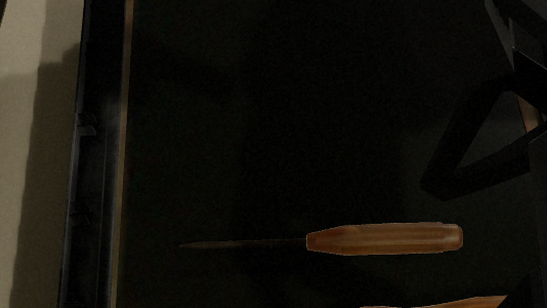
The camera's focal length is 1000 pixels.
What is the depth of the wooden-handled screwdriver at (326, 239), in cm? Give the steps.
Actual size: about 13.6 cm
Opposite edges: (185, 243), (462, 237)
Apparent size = sqrt((462 - 185)^2 + (243 - 237)^2) = 277 px
Depth = focal length * actual size / apparent size = 1000 * 13.6 / 277 = 49.1 cm
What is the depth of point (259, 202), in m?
0.52
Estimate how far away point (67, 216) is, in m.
0.49
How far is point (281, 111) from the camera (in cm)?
55.9
